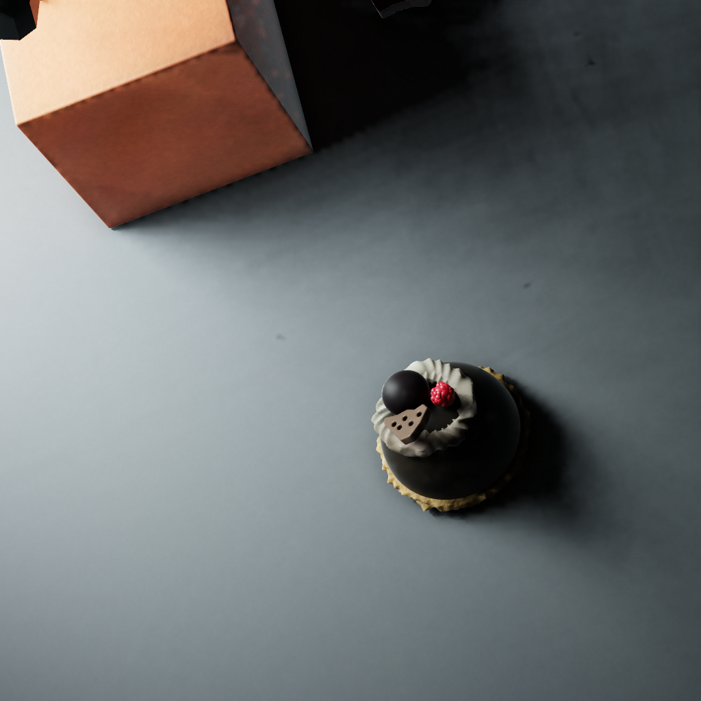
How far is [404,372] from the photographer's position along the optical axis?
95.5 centimetres

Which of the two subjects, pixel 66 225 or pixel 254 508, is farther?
pixel 66 225

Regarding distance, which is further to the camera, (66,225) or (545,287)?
(66,225)

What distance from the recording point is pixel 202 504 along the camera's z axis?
100.9 cm

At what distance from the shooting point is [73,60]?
3.266 ft

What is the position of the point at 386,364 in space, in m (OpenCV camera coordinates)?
(0.015, 0.006, 1.009)

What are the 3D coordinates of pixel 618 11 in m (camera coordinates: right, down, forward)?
(0.117, -0.148, 1.042)

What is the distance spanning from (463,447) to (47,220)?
0.252 metres

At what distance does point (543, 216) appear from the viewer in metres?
1.014

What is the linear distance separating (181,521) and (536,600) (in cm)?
16.0

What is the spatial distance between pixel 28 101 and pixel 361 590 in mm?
245

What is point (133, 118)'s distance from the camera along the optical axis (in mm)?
1006

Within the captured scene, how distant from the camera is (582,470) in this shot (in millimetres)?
963

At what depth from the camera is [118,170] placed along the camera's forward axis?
1038 mm

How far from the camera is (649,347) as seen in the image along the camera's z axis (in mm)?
975

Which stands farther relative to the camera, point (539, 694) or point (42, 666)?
point (42, 666)

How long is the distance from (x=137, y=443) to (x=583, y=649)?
221 mm
